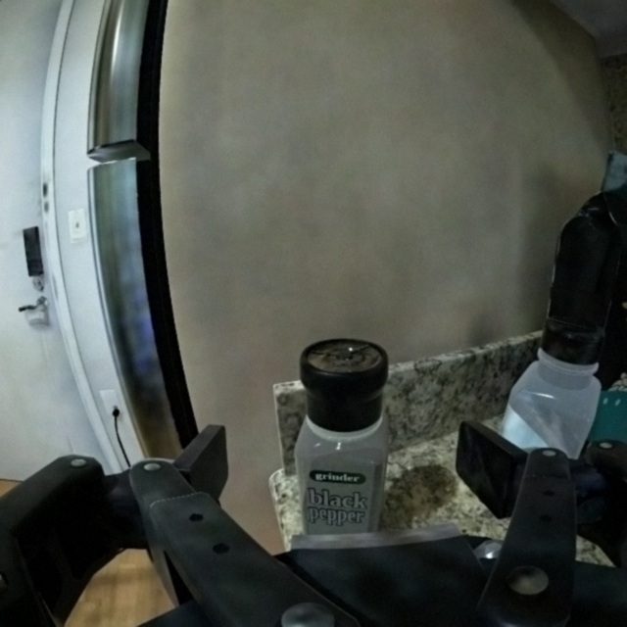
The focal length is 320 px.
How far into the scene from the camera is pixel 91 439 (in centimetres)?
117.4

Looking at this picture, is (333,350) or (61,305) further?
(61,305)

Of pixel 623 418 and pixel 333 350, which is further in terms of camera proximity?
pixel 623 418

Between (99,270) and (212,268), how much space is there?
4.50 inches

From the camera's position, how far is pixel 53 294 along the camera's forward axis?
3.208 ft

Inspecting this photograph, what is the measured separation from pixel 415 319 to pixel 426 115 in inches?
7.92

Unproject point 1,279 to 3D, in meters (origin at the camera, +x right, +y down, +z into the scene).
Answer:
(-1.274, -0.138, 0.885)

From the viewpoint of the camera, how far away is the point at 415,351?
32.1cm

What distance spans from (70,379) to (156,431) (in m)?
1.17

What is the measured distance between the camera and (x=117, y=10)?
0.17 metres

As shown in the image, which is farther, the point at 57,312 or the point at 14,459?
the point at 14,459

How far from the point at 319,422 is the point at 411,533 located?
0.428 ft

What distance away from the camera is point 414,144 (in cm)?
25.9

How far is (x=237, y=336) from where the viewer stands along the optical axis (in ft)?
0.88

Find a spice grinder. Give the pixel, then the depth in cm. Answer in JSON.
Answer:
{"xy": [351, 464], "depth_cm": 17.2}

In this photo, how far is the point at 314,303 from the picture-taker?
10.93 inches

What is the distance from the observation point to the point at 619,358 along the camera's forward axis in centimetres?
21.3

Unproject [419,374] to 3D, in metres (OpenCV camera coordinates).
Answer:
(0.106, 0.061, 0.308)
